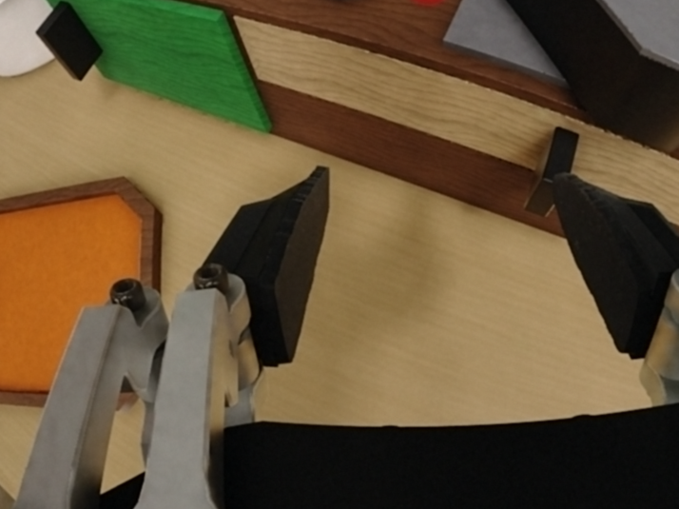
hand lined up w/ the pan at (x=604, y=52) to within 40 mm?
No
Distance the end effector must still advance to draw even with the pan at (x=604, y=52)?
17 mm
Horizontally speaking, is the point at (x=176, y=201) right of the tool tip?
No
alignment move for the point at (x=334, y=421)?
Left 45 mm and down 144 mm
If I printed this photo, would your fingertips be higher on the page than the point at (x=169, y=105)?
No
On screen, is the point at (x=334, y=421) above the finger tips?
No
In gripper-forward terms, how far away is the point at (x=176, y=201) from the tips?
118 mm
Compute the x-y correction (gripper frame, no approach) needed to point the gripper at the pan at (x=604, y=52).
Right 50 mm and up 35 mm
